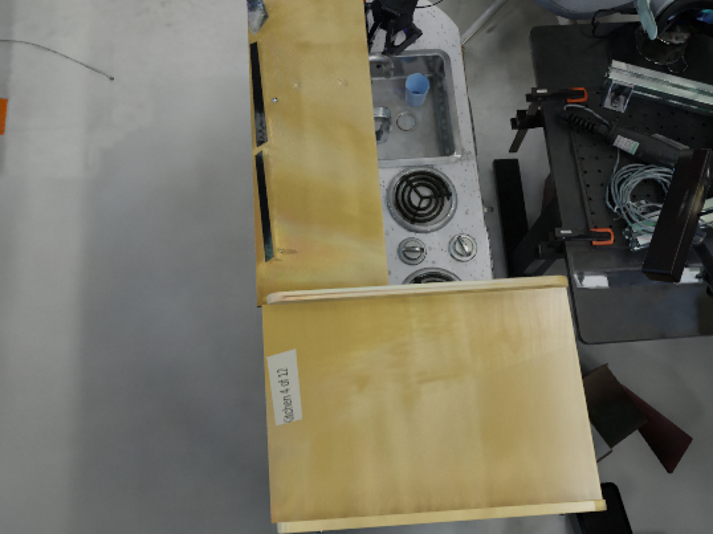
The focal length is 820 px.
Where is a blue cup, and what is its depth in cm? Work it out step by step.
Pixel: (419, 93)
Opposite edges: (417, 72), (417, 106)
Size in pixels = 106 - 72 = 34 px
Real size ≈ 7.0 cm
Distance = focal length * real size / size in pixels = 820 * 7.0 / 34 = 168.8 cm
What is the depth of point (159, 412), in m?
1.957
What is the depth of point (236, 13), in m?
2.332
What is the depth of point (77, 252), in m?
2.089
